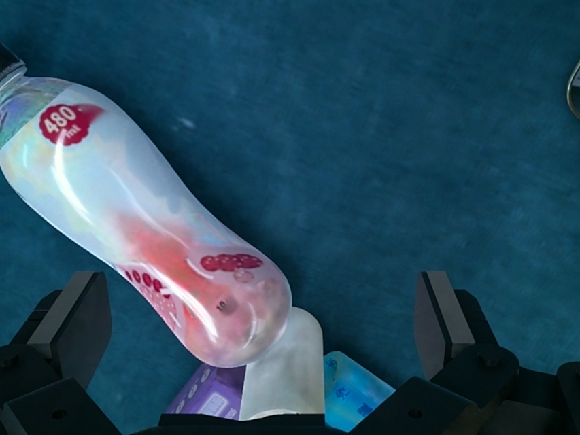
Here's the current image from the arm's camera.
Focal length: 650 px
The distance from the camera to point [412, 84] comes out to 35.5 cm.
Point [214, 427] has a depth from the camera of 12.0 cm.
Point [281, 83] has a depth from the camera of 35.6 cm.
